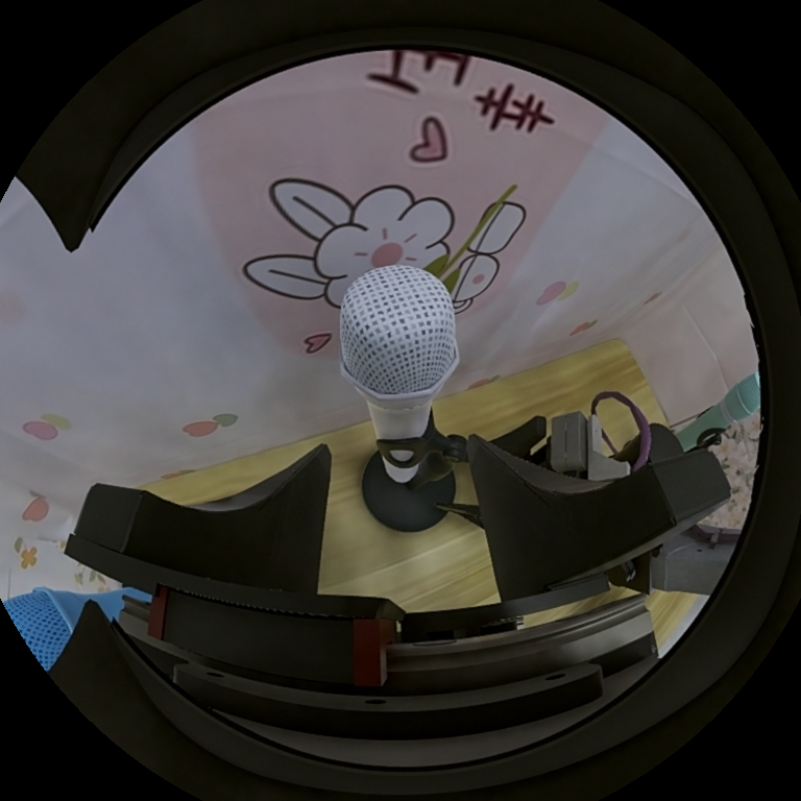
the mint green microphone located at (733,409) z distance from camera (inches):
8
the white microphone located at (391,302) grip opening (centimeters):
5
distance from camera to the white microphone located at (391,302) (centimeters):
10
